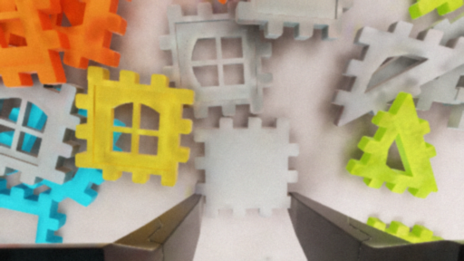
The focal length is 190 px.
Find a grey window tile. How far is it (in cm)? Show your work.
Position in the image: (195, 31)
Opposite edges: (173, 62), (271, 54)
Span in the image = sqrt((271 - 173)**2 + (62 - 54)**2) = 98 px
True span ~ 4.8 cm
Distance = focal length * true span / span in the image = 190 * 4.8 / 98 = 9.3 cm
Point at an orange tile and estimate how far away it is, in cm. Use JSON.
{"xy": [90, 43], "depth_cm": 7.9}
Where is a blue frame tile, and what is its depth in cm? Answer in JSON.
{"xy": [49, 220], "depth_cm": 10.1}
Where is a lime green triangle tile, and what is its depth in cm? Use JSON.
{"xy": [419, 182], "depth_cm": 10.1}
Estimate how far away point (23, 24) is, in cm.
7.4
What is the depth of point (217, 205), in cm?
9.9
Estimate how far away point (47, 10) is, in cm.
7.3
